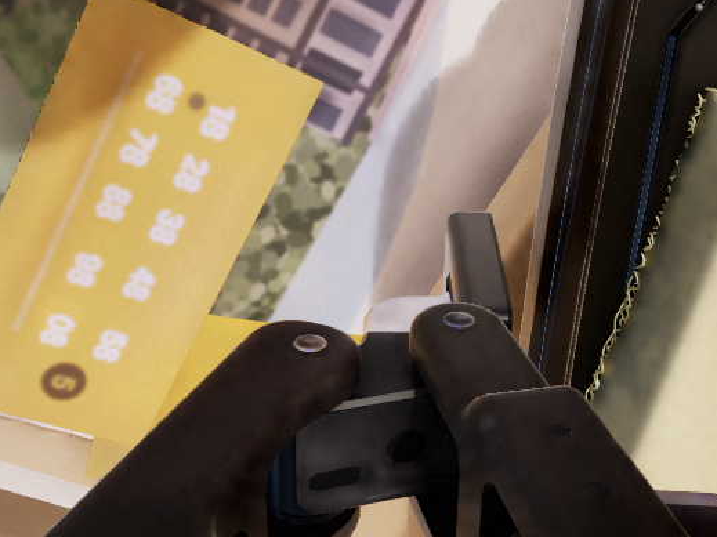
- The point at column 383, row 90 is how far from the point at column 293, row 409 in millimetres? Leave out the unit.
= 128
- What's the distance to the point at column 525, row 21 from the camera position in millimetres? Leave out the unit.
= 225
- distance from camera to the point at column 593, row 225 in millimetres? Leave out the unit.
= 166
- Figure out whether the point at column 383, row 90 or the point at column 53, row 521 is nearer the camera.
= point at column 383, row 90
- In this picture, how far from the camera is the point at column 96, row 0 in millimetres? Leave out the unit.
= 197
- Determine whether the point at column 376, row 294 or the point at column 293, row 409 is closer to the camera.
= point at column 293, row 409
